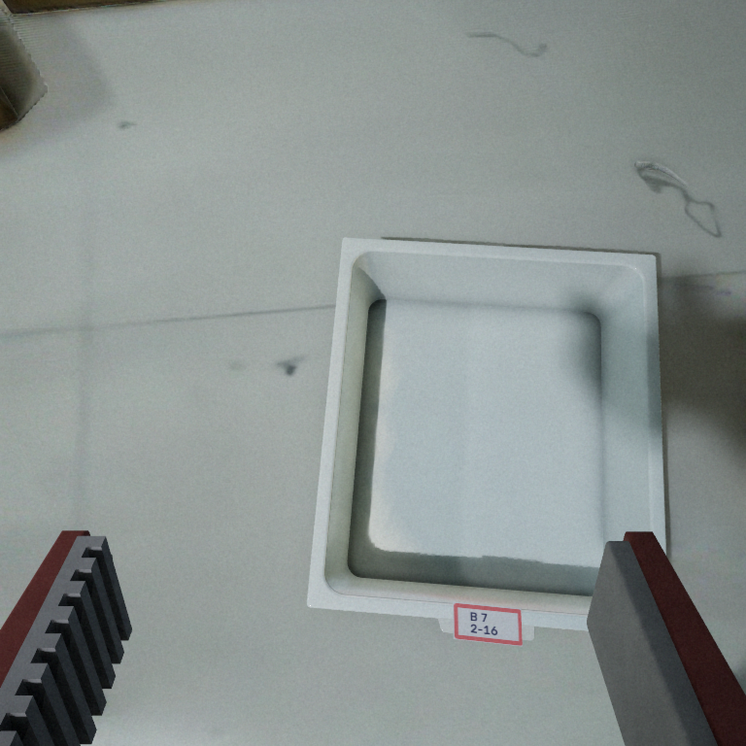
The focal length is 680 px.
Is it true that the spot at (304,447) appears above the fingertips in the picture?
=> yes
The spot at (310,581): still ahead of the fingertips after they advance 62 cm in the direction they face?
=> no
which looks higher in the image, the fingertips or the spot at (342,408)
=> the spot at (342,408)
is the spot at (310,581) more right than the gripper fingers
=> no
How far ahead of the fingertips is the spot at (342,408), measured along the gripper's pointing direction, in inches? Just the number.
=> 14.6
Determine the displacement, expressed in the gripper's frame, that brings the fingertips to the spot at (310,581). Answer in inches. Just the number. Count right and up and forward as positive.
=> -1.7, -12.1, 10.7
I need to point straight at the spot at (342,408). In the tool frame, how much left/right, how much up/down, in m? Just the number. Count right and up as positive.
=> -0.022, -0.226
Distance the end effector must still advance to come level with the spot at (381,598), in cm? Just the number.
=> 26.1
